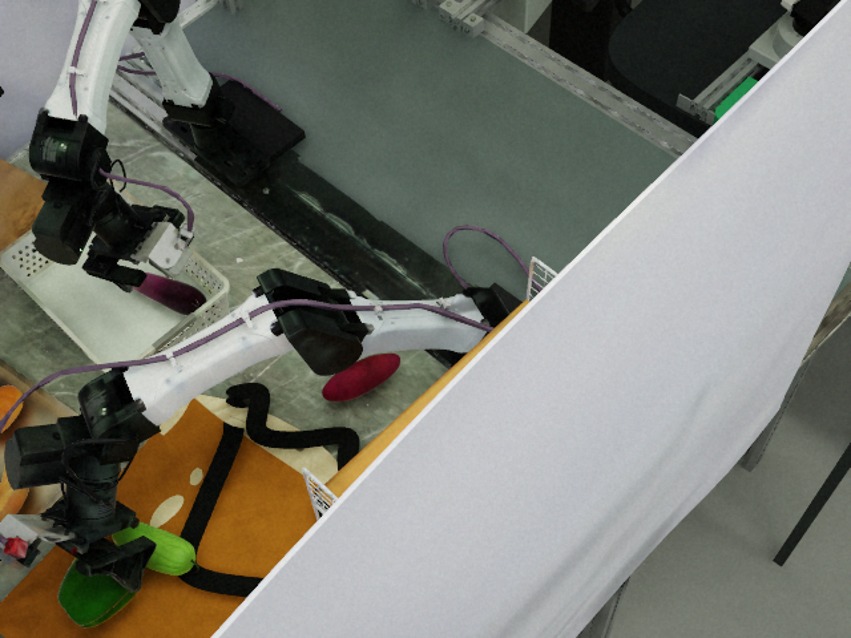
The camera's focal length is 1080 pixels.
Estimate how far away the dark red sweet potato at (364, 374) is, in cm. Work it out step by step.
Actual size ≈ 11.9 cm
Endpoints: (325, 398), (398, 355)
Apparent size = √((398 − 325)² + (398 − 355)²) = 85 px
Depth = focal length × actual size / apparent size = 1080 × 11.9 / 85 = 151.2 cm
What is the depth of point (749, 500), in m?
2.194
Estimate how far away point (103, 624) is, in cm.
134.7
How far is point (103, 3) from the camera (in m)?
1.311
